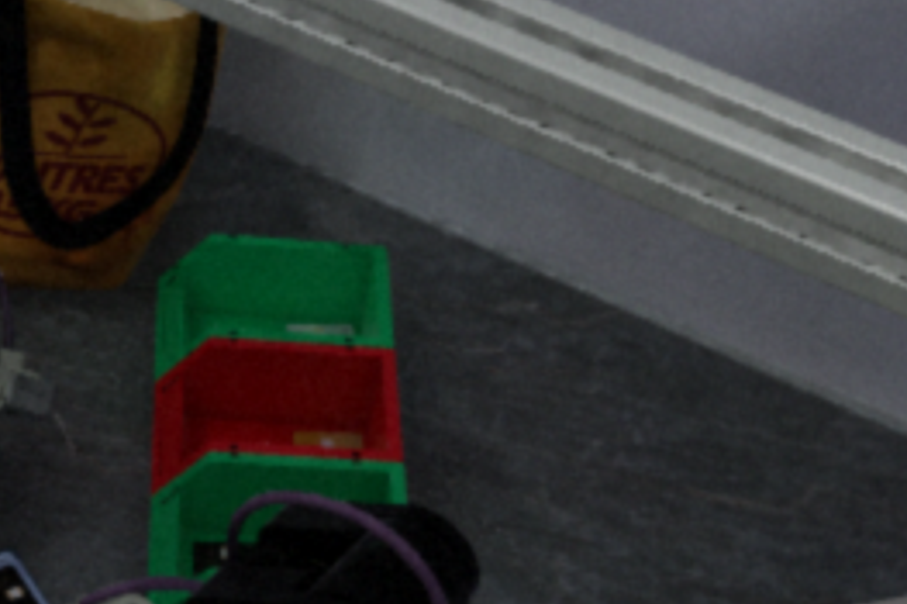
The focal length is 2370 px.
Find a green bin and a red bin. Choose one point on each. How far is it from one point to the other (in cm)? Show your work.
Green bin: pixel (201, 298), depth ≈ 191.7 cm
Red bin: pixel (201, 412), depth ≈ 183.2 cm
Gap across the image ≈ 8.8 cm
Depth gap = 191.7 - 183.2 = 8.5 cm
Distance = √(gap across the image² + depth gap²) = √(8.8² + 8.5²) = 12.2 cm
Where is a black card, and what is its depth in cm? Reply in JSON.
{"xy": [5, 602], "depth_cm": 166.4}
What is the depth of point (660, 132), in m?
0.61
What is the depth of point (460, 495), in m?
1.81
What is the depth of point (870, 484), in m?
1.88
